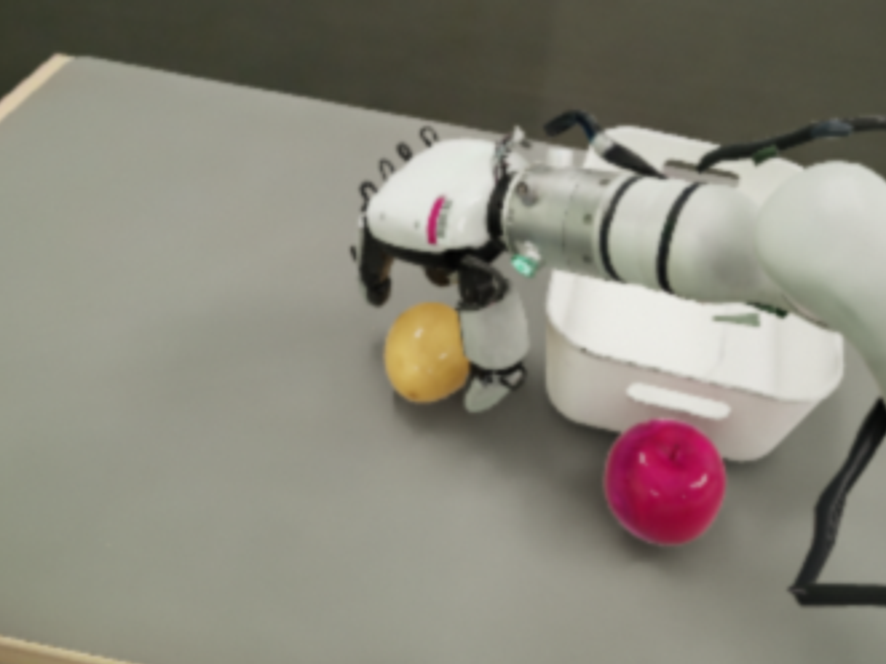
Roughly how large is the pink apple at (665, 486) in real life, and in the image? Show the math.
Actual size ~ 8.2 cm
Endpoints: (665, 418), (665, 546)
Size in the image = 546 - 418 = 128 px
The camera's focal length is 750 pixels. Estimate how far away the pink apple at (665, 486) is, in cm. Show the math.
Depth = focal length * actual size / size in the image = 750 * 8.2 / 128 = 48.0 cm
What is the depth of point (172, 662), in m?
0.426
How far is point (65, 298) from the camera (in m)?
0.587
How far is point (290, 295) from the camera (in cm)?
61.4
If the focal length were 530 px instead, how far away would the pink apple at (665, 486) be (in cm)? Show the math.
Depth = focal length * actual size / size in the image = 530 * 8.2 / 128 = 34.0 cm
